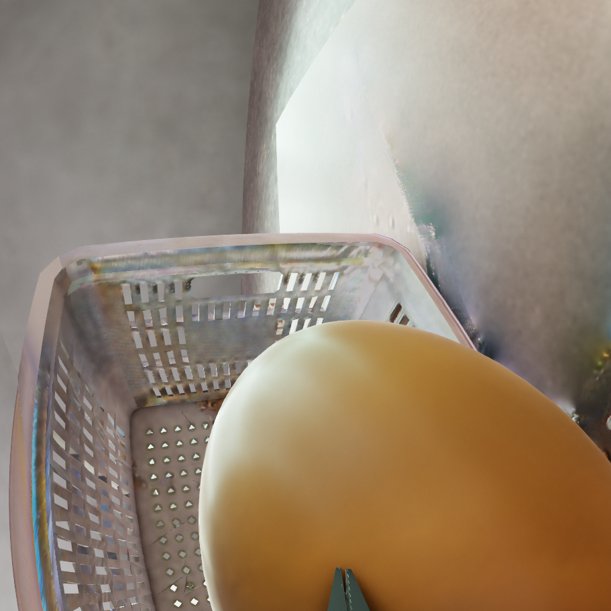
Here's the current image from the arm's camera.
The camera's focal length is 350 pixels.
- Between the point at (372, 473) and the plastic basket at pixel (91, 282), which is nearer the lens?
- The point at (372, 473).
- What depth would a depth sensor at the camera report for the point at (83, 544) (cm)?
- Roughly 19.2cm.
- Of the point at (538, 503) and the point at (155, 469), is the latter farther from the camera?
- Yes.
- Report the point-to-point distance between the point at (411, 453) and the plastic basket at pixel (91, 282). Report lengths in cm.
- Roughly 30.1cm.
